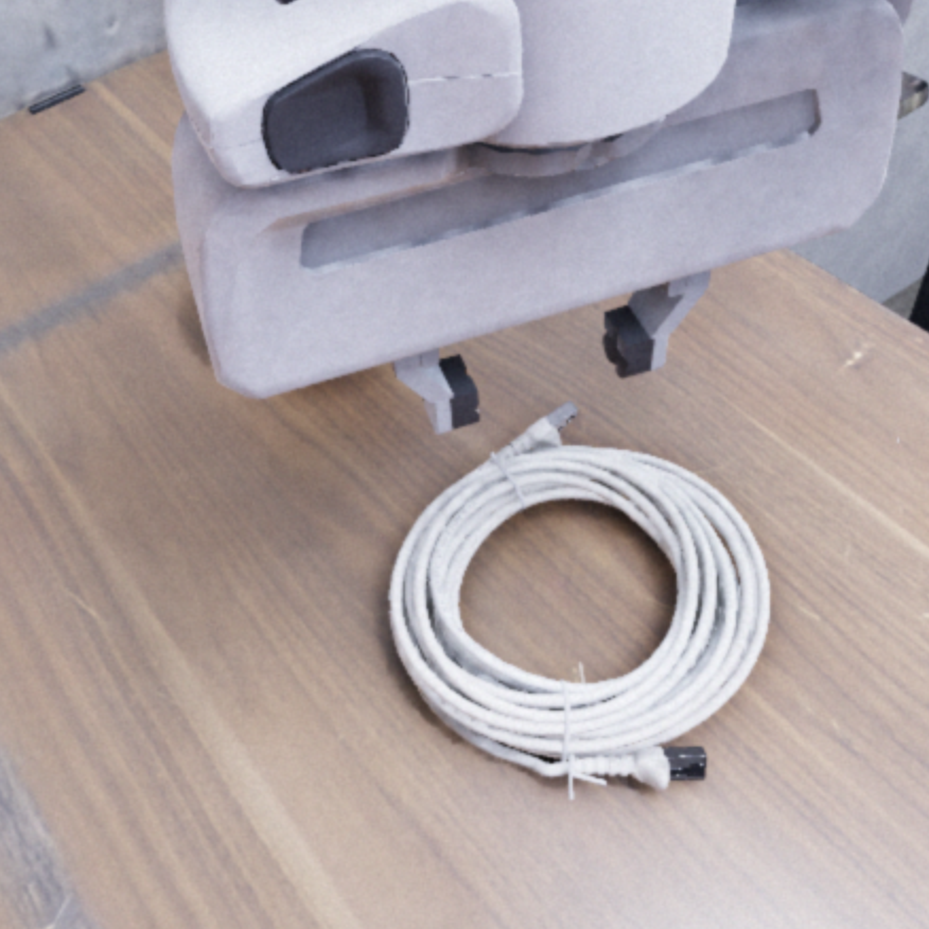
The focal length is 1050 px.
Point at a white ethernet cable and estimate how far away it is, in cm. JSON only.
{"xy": [667, 705], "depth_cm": 39.1}
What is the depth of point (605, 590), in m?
0.450
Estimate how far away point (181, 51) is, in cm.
22.8
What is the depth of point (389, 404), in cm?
53.2
